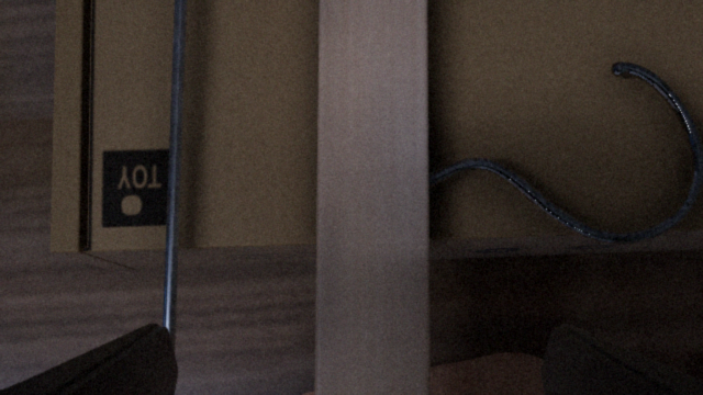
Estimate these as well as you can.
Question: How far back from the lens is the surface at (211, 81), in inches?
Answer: 8.3

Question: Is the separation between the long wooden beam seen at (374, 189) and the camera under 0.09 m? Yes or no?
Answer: No.

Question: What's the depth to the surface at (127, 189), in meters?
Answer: 0.205

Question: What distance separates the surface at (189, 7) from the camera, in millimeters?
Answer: 213

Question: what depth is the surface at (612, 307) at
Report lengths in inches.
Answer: 10.5

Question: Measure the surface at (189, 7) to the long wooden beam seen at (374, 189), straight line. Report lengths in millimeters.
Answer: 72

